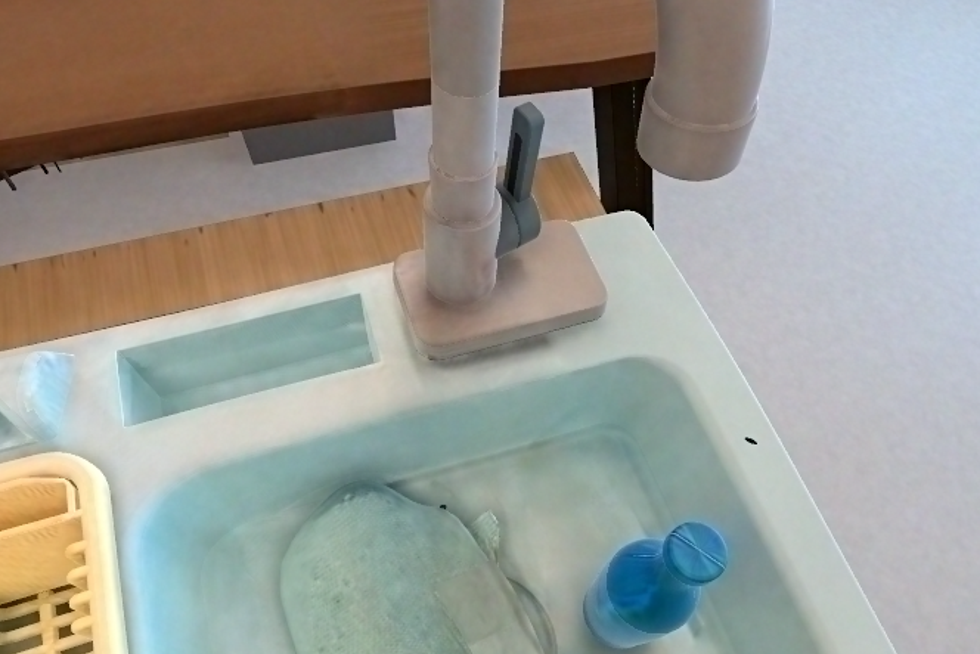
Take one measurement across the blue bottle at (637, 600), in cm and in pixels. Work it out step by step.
Actual size ≈ 3.0 cm
Endpoints: (607, 562), (665, 634)
Size in the image = √((665 − 607)² + (634 − 562)²) = 92 px
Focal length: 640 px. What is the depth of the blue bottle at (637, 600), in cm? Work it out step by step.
Distance from the camera = focal length × actual size ÷ size in the image = 640 × 3.0 ÷ 92 = 20.9 cm
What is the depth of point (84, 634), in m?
0.196
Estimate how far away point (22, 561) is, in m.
0.213
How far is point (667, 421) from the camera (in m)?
0.274
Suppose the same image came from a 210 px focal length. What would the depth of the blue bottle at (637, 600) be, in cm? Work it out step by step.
Distance from the camera = focal length × actual size ÷ size in the image = 210 × 3.0 ÷ 92 = 6.8 cm
